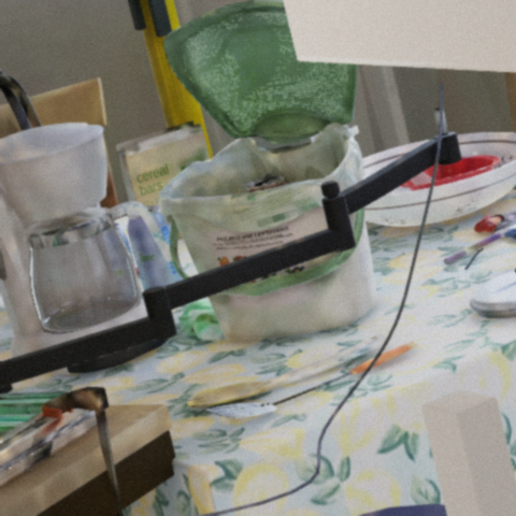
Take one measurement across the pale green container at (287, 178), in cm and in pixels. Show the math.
Real span: about 28.3 cm
Edge pixels: (160, 199), (363, 167)
Span in pixels = sqrt((363 - 160)^2 + (199 - 167)^2) = 206 px
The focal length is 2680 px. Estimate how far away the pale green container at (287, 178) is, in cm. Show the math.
Depth = focal length * real span / span in pixels = 2680 * 28.3 / 206 = 368.2 cm
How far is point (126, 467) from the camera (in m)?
3.132
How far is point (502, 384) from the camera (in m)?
3.324
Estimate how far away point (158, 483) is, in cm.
318.0
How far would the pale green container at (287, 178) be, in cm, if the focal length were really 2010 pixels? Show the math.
Depth = focal length * real span / span in pixels = 2010 * 28.3 / 206 = 276.1 cm
